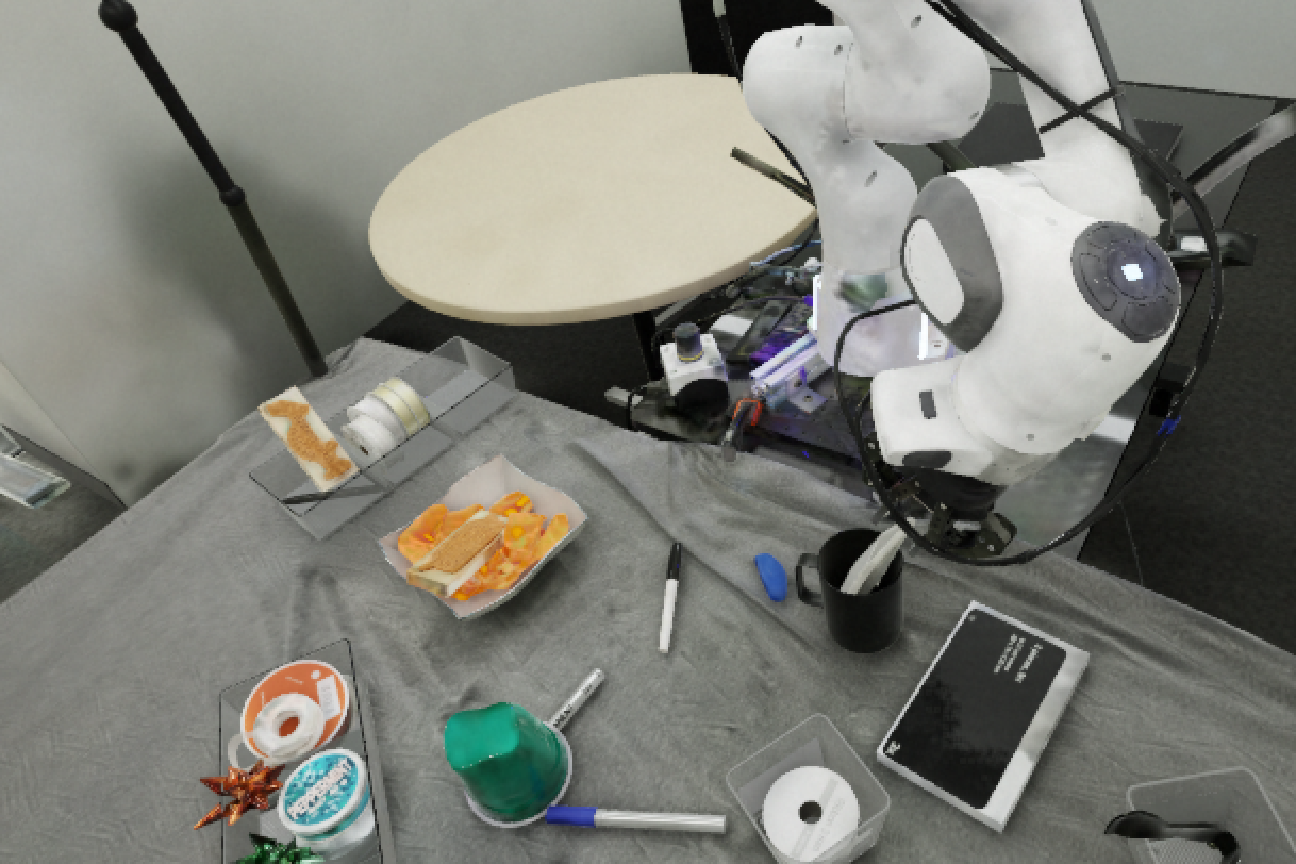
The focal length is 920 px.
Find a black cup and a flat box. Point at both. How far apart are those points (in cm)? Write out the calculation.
Black cup: pixel (879, 607), depth ≈ 86.4 cm
Flat box: pixel (986, 703), depth ≈ 84.8 cm
Difference across the image ≈ 12.8 cm
Depth difference = 86.4 - 84.8 = 1.6 cm
Straight-line distance = √(difference across the image² + depth difference²) = √(12.8² + 1.6²) = 12.9 cm
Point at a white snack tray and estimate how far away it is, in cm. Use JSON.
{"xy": [496, 486], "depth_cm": 112.1}
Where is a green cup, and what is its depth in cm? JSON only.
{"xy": [524, 762], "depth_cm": 78.2}
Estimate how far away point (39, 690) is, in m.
1.02
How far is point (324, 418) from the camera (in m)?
1.31
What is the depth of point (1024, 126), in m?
1.66
